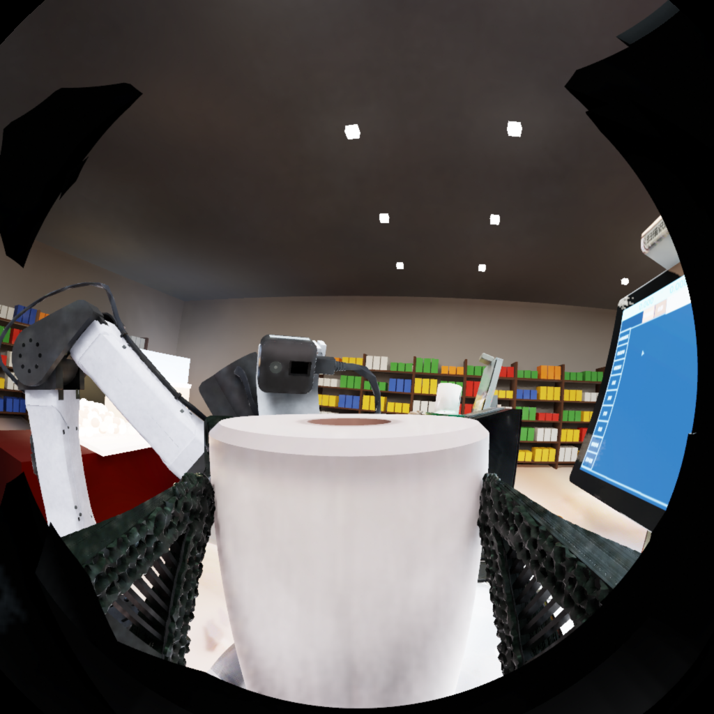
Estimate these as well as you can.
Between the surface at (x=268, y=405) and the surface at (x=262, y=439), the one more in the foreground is the surface at (x=262, y=439).
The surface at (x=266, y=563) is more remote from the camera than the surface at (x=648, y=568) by 72 millimetres.
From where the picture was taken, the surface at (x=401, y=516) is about 79 millimetres away.
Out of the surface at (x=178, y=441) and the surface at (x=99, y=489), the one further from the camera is the surface at (x=99, y=489).
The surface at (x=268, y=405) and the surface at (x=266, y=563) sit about 186 millimetres from each other.
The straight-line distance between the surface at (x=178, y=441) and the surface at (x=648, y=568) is 333 millimetres.
